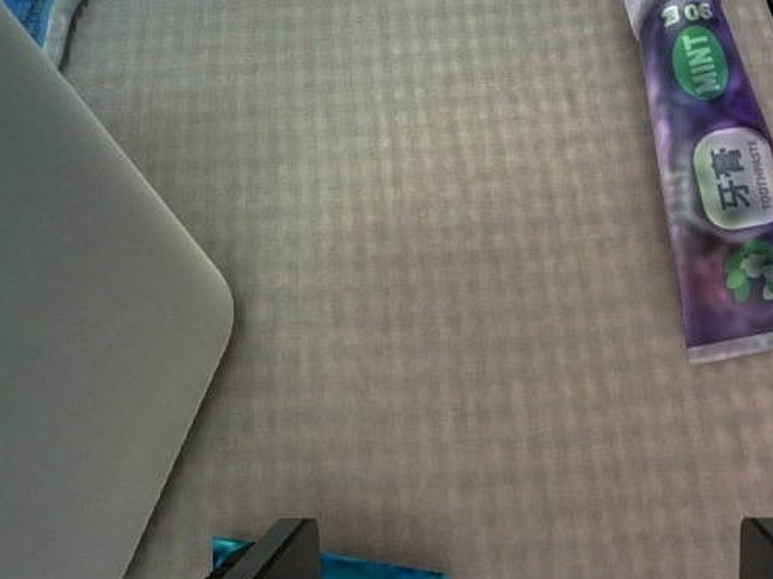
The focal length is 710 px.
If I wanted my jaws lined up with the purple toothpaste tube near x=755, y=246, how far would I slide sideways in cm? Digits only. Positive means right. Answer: 7.7
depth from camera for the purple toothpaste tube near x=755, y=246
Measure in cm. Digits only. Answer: 23.9
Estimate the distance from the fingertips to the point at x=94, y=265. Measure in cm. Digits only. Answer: 12.0
